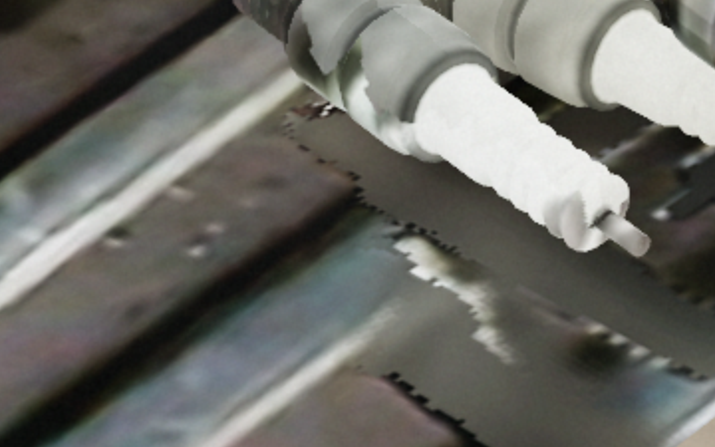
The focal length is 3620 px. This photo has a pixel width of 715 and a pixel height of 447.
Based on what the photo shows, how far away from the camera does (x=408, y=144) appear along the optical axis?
48.0 centimetres

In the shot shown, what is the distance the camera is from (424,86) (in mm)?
476

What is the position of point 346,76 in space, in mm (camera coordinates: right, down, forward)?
(-1, -20, 483)

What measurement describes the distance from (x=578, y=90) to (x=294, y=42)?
0.039m

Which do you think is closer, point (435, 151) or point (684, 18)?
point (684, 18)

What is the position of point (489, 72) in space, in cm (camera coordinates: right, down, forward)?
(1.8, -2.0, 48.2)

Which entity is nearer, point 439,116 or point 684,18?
point 684,18

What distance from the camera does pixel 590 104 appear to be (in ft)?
1.604

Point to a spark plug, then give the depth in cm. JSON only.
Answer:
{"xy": [435, 106], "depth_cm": 47.5}

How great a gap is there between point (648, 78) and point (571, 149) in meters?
0.022

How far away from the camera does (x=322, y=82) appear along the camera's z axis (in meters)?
0.489

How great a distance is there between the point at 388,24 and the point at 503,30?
0.019 m

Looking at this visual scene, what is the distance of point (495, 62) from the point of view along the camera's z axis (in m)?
0.498

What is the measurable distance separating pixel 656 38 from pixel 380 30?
3.7 centimetres

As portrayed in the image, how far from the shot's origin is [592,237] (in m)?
0.462

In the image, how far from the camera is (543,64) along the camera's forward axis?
1.601 ft

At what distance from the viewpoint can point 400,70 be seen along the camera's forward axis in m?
0.477
